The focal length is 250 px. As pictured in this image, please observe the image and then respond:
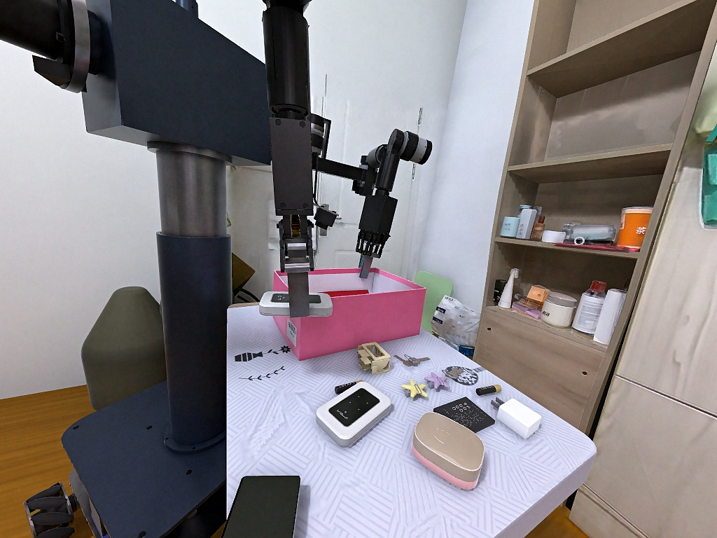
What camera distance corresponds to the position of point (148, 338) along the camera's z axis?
104.5 cm

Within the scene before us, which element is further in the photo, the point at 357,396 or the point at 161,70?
the point at 161,70

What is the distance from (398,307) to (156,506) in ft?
2.234

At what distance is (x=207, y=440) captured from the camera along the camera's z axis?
0.681m

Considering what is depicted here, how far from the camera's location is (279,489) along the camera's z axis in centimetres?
20.7

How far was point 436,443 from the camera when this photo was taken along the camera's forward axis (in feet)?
0.842

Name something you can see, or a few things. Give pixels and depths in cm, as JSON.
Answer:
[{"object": "white charger", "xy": [526, 417], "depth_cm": 31.4}, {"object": "white wifi router", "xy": [275, 300], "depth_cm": 31.8}, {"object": "rounded case", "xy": [461, 446], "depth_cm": 25.6}]

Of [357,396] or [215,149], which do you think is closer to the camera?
[357,396]

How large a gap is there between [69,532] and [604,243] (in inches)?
68.76

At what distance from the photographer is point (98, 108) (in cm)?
44.7

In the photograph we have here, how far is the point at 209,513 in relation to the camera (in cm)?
64.3

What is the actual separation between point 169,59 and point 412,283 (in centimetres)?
62.9

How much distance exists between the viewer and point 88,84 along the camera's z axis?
0.454 meters

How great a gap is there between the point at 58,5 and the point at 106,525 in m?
0.912

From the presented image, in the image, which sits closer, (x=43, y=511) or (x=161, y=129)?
(x=161, y=129)

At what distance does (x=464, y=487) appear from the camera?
9.38 inches

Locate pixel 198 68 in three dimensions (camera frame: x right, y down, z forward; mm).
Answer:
(-312, -391, 482)

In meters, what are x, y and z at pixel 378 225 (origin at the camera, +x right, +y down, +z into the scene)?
(0.050, -0.107, 0.614)
